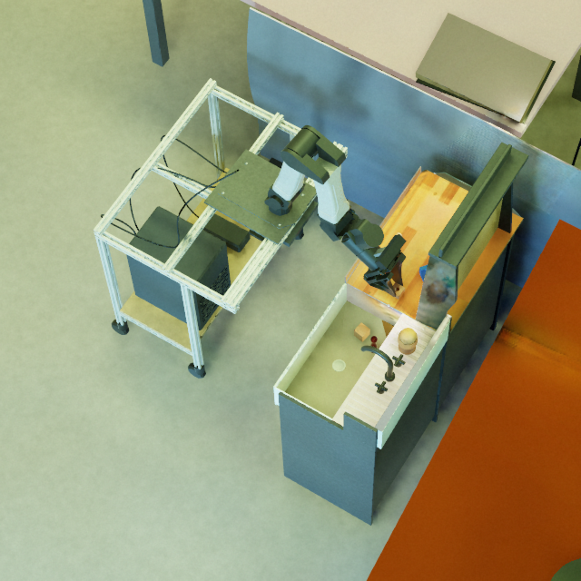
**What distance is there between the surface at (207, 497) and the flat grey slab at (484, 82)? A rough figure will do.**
4 feet.

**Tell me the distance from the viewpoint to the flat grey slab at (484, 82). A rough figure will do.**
14 feet.

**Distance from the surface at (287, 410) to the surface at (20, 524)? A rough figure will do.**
3 feet.

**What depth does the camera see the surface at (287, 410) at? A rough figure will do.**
14 feet.

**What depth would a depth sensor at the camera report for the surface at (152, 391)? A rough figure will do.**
16 feet.

